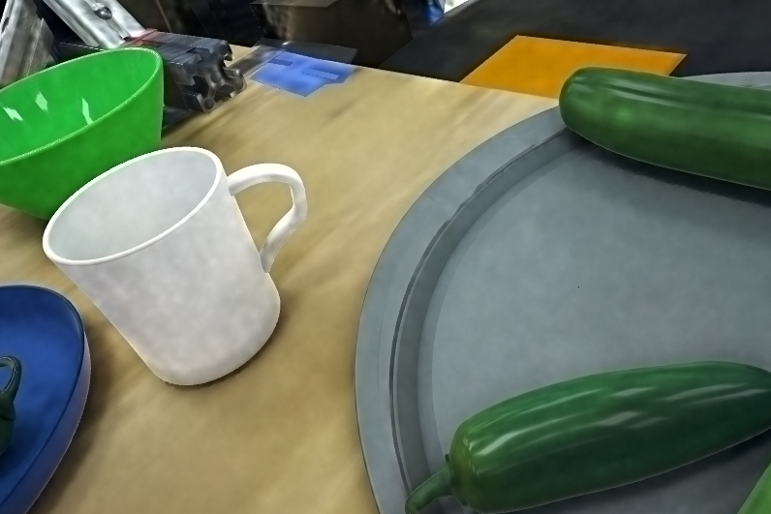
- Determine the physical width of the white cup seen at x=156, y=257. I need it in centimeters.
- 9.1cm
- Where along the depth axis is the large cucumber seen at x=763, y=123, counting from the camera? I need it in centimeters.
- 25.4cm
- Could you tell me how far apart the large cucumber seen at x=763, y=123 and the white cup seen at x=156, y=257 really are? I need it in centimeters.
- 24.7cm
- I want to know how far the white cup seen at x=156, y=257 is from the camera. I need it in centimeters.
- 22.2cm
